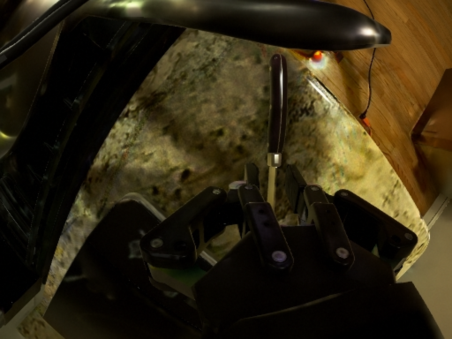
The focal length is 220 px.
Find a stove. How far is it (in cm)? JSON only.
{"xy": [101, 67], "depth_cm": 16.0}
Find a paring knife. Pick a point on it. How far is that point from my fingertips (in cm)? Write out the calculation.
Where the fingertips would meet: pixel (269, 174), depth ≈ 16.8 cm
Paring knife: pixel (274, 146), depth ≈ 17.3 cm
Ahead = object depth − fingertip depth = 17.3 − 16.8 = 0.5 cm
Right of the fingertips ≈ 0.5 cm
Down from the fingertips ≈ -2.3 cm
Distance = √(ahead² + right² + down²) = √(0.5² + 0.5² + (-2.3)²) = 2.4 cm
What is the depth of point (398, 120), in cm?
102.3
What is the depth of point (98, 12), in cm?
8.8
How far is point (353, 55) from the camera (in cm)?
95.9
